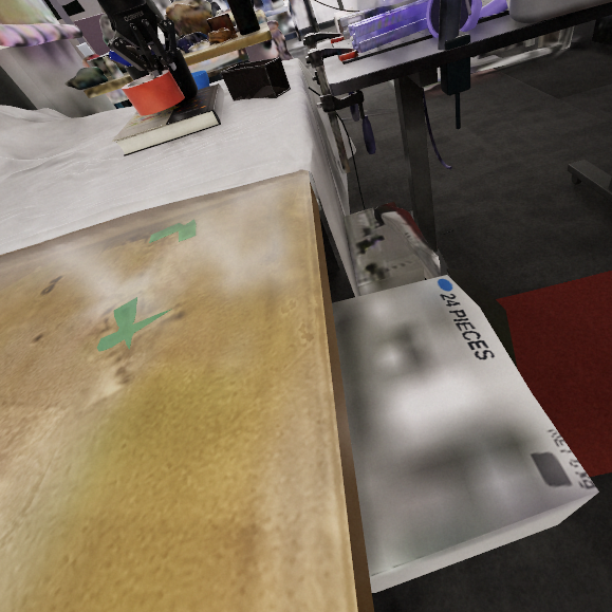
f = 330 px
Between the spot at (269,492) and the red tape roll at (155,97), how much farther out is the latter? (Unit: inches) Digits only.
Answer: 23.6
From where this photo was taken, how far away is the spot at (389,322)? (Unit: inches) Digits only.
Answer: 21.8
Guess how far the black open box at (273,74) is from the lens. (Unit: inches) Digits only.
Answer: 31.7
